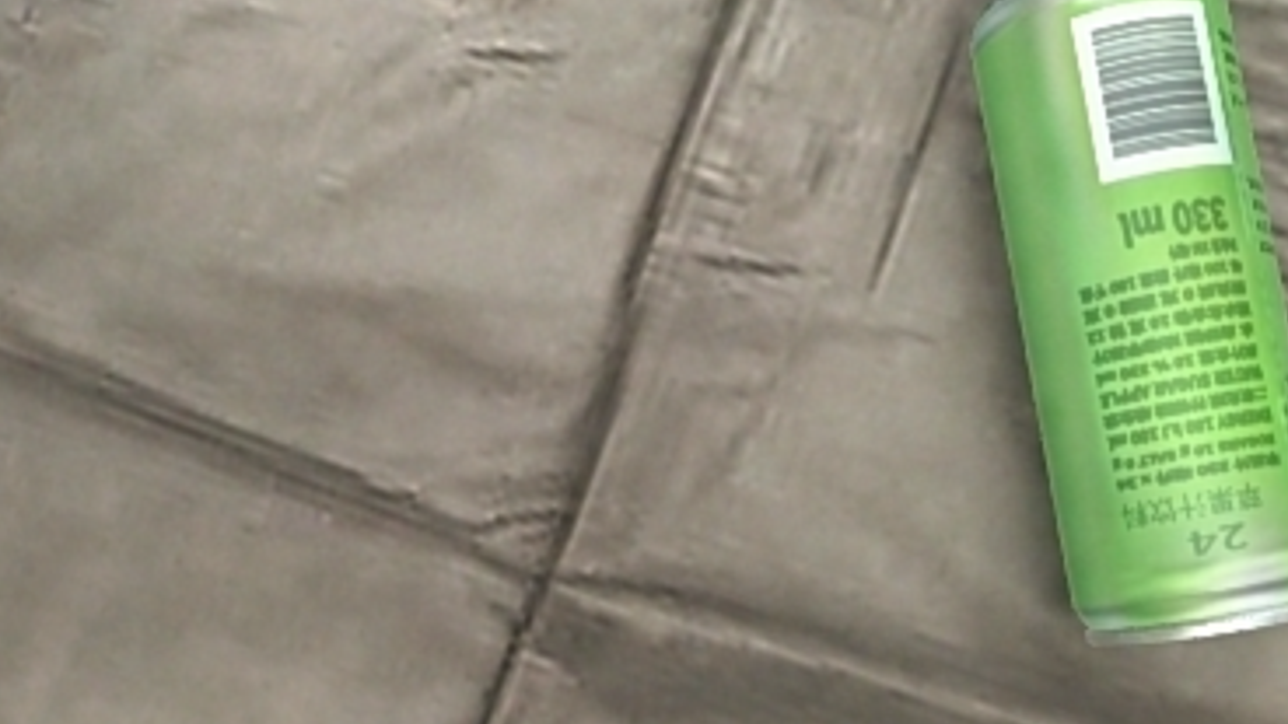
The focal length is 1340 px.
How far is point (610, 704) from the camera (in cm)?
33.1
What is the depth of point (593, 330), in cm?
33.5
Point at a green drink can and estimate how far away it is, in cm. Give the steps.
Pixel: (1191, 250)
Edges: (1018, 312), (1276, 265)
Span in pixels = √((1276 − 1018)² + (312 − 265)²) = 262 px
Real span ≈ 5.5 cm
Depth = focal length × real span ÷ span in pixels = 1340 × 5.5 ÷ 262 = 28.1 cm
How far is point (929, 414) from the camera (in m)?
0.332
